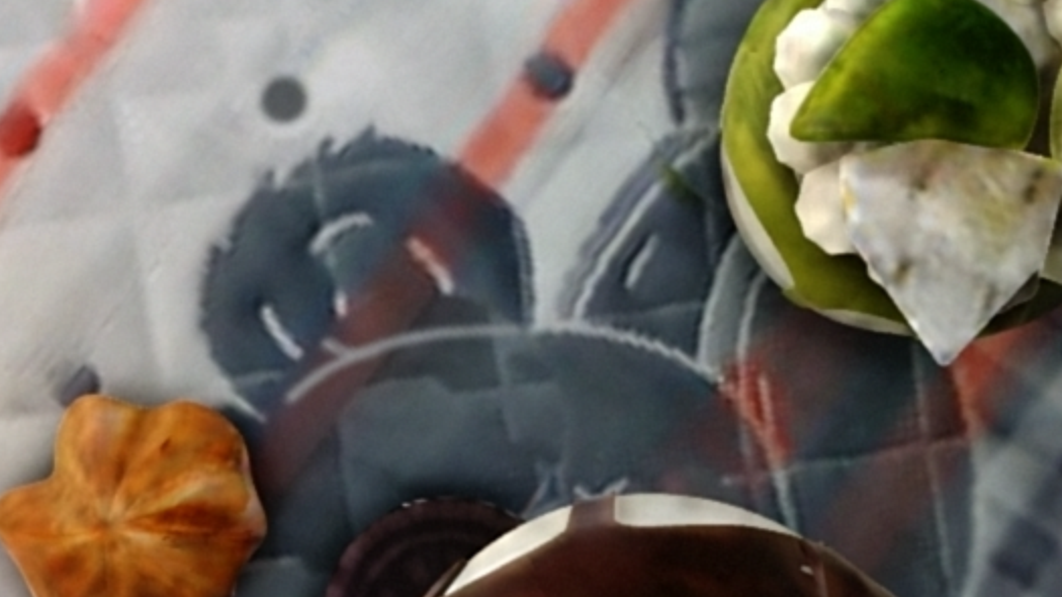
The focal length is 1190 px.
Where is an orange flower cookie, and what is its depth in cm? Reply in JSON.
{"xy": [142, 500], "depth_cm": 20.3}
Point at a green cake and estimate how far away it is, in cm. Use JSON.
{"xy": [953, 81], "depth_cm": 16.2}
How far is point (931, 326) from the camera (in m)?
0.160
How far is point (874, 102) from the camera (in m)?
0.161
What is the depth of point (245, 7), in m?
0.217
